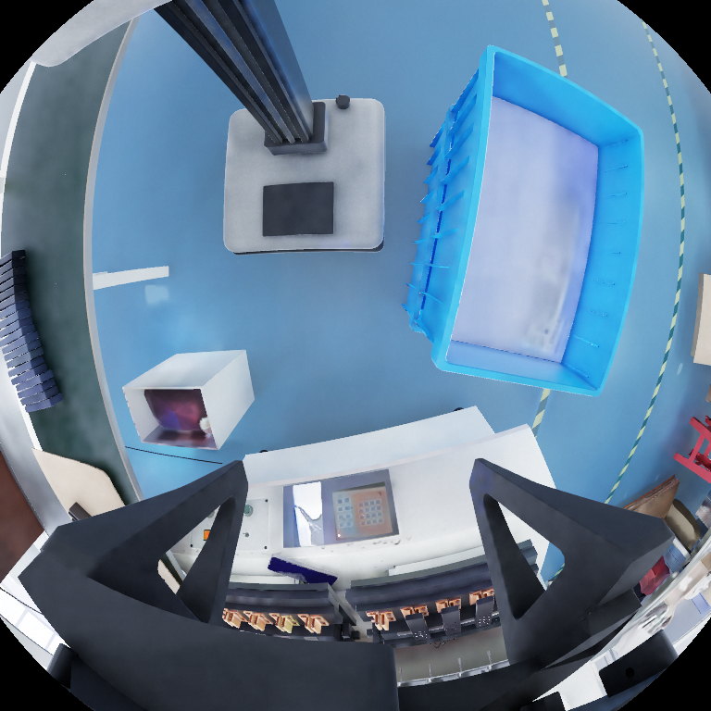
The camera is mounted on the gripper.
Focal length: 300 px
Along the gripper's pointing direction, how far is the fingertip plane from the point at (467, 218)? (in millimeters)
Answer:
about 385 mm
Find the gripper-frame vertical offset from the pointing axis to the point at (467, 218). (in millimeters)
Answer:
148 mm up
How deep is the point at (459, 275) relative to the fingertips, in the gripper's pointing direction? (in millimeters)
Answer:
about 380 mm
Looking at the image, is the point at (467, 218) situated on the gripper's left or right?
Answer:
right
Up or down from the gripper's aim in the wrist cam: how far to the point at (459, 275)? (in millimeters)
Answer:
53 mm up
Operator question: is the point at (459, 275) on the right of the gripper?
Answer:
yep
